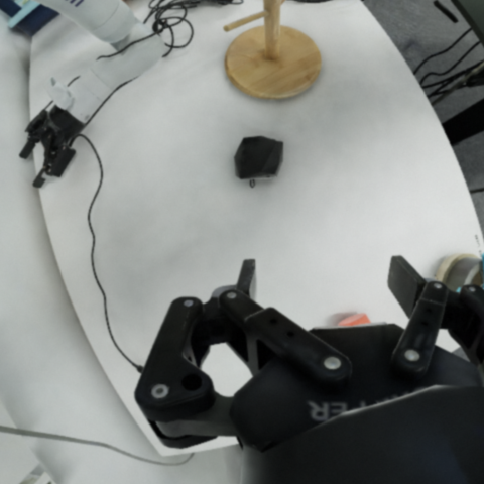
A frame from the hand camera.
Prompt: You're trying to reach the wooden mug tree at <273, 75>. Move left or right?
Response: Left

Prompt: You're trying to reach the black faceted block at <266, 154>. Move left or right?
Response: Left

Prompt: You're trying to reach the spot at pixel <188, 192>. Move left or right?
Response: Left

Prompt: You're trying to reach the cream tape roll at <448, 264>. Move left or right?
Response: Right

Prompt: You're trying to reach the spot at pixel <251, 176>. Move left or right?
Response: Left

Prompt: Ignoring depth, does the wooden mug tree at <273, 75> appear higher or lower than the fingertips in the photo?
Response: Higher

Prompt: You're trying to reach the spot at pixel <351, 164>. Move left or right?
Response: Right

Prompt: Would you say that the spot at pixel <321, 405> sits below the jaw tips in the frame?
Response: Yes

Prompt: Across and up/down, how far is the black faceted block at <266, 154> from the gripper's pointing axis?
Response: Left by 4.3 cm, then up by 5.8 cm

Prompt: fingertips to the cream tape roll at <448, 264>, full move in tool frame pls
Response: Right by 25.6 cm, then down by 9.9 cm, then forward by 19.9 cm

